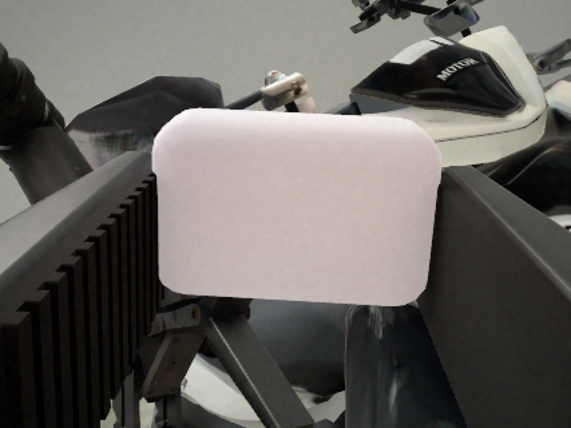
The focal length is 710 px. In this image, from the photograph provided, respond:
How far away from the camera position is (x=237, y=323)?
349mm

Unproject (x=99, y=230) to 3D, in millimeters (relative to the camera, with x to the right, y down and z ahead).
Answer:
(-19, 2, 71)

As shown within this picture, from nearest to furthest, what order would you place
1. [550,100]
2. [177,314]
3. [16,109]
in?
[177,314] < [16,109] < [550,100]

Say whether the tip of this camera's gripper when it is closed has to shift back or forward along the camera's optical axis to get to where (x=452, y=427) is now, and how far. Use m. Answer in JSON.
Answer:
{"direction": "forward", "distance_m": 0.510}

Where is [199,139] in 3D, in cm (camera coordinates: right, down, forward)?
(-1.1, -1.0, 9.5)

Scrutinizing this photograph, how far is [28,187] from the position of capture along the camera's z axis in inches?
18.47

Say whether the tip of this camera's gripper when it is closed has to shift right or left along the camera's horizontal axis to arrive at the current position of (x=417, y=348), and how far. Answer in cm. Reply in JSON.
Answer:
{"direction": "right", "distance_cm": 11.5}

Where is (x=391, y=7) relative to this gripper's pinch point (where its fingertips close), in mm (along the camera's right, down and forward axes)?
(110, -220, 645)

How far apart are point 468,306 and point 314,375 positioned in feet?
2.76

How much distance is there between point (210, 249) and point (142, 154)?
0.062ft

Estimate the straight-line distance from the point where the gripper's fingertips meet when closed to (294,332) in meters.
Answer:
0.88

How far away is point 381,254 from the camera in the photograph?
99mm

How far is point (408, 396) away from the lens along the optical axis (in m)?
0.65

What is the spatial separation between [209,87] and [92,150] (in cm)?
10.7

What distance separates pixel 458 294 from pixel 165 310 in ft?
0.99

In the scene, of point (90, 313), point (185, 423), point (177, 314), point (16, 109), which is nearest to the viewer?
point (90, 313)

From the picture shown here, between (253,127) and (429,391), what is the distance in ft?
1.89

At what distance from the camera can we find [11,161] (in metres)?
0.49

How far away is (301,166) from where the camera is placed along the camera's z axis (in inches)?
3.77

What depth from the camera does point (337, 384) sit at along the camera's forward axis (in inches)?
34.47

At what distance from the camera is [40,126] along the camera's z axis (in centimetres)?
51.6

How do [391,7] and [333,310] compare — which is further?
[333,310]

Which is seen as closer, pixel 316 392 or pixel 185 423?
pixel 316 392

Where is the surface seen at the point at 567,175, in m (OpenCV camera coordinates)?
(0.228, -0.031, 0.585)

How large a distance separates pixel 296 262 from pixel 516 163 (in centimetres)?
55.3

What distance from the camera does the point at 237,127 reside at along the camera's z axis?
0.314 feet

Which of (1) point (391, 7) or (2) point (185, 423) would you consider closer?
(1) point (391, 7)
